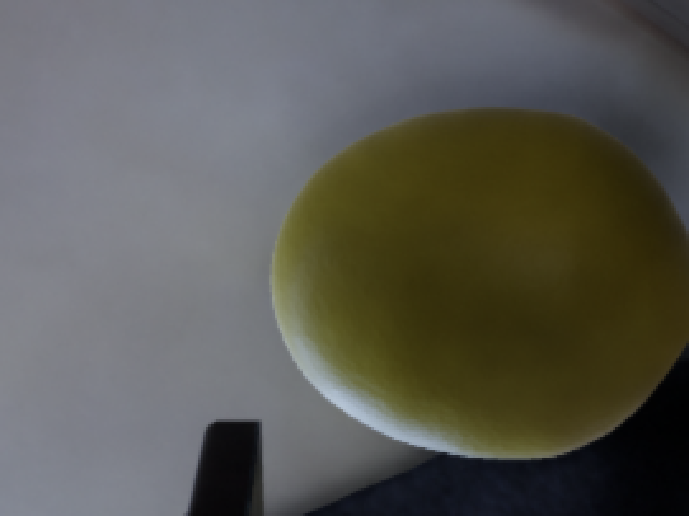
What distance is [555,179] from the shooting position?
217 mm

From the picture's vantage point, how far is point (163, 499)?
33.1 centimetres

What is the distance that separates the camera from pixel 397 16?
0.834ft

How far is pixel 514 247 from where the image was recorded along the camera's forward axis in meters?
0.21

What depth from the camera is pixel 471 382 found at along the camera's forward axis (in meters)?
0.22

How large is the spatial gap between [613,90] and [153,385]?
0.13 m

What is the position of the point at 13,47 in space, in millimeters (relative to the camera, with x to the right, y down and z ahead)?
(-69, -44, 268)

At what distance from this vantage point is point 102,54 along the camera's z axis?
266 mm

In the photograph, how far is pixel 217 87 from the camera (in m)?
0.27

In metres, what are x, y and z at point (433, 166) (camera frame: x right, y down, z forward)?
(0.015, -0.016, 0.221)

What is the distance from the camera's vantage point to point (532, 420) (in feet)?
0.72

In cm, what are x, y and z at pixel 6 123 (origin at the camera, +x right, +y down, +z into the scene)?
(-7.4, -2.9, 27.8)

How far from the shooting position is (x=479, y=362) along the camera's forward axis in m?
0.21
